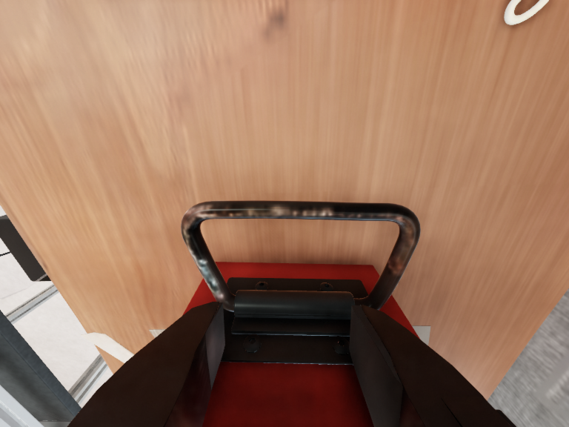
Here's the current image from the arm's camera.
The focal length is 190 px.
Move the end effector until it points at the spot at 103,338 — how far in each direction, sideways and vertical? Answer in a sentence.
To center the spot at 103,338 on the tool axis, the gripper moves 17.1 centimeters to the left and 8.2 centimeters down.
Sideways and up-down adjustment to point the claw at the spot at 343,30? Answer in a sentence.
Along its own axes, the gripper should go toward the spot at 343,30 by 2.6 centimeters to the right and 13.1 centimeters up.
What is the separation between the fingertips and the spot at 278,15? Answer in a sentence.
The straight-line distance between the gripper tips and the spot at 278,15 is 14.0 centimeters.
